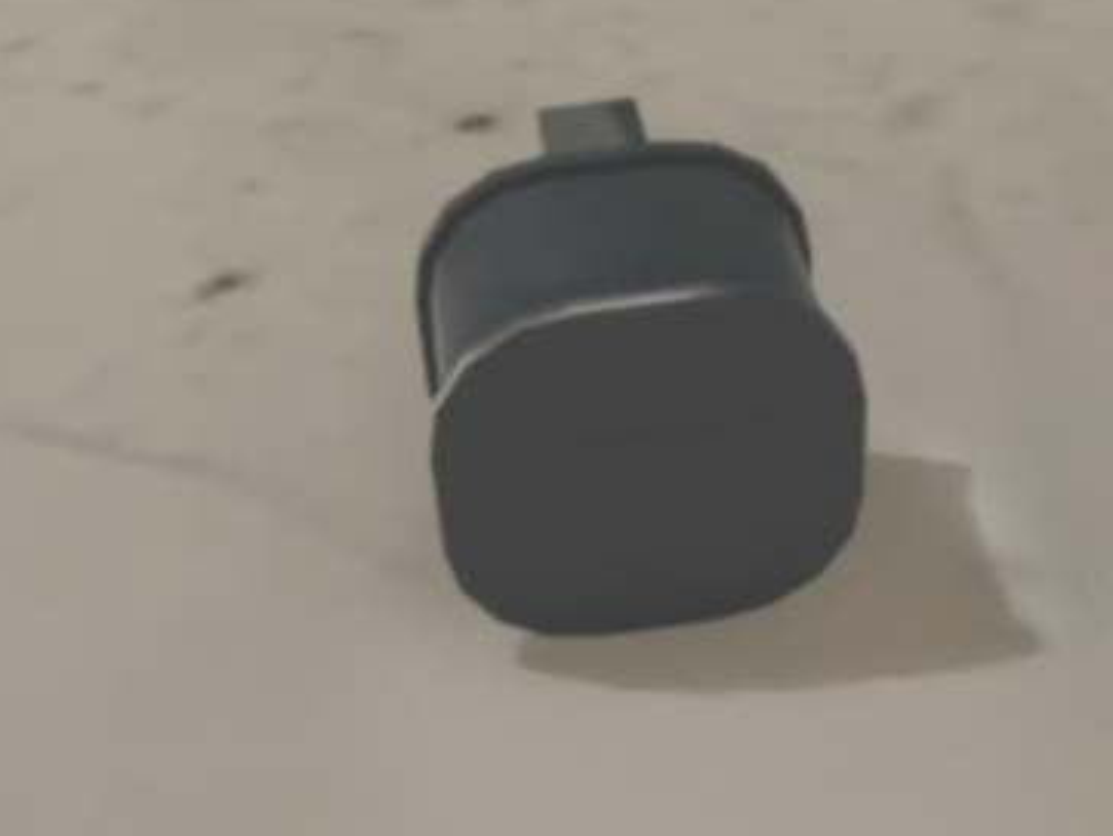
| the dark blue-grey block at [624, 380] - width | 2.9 centimetres |
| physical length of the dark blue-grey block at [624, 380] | 4.1 centimetres |
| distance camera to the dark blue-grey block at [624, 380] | 13.4 centimetres |
